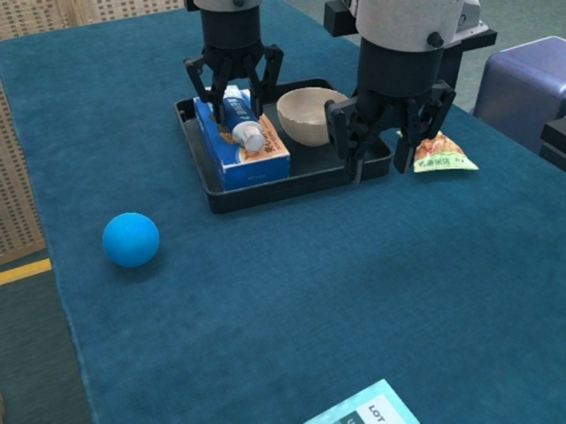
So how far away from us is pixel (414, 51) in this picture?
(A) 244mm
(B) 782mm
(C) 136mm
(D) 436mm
(D) 436mm
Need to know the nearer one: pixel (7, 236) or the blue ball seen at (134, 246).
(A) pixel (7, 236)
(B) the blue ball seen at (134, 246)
(B) the blue ball seen at (134, 246)
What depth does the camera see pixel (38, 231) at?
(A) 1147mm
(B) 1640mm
(B) 1640mm
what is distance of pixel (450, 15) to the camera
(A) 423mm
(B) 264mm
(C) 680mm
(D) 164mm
(A) 423mm
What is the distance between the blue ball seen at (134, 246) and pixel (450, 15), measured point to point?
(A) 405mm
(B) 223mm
(A) 405mm
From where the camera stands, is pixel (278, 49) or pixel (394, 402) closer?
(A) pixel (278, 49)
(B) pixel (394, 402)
(B) pixel (394, 402)
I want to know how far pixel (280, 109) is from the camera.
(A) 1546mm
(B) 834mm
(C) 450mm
(B) 834mm
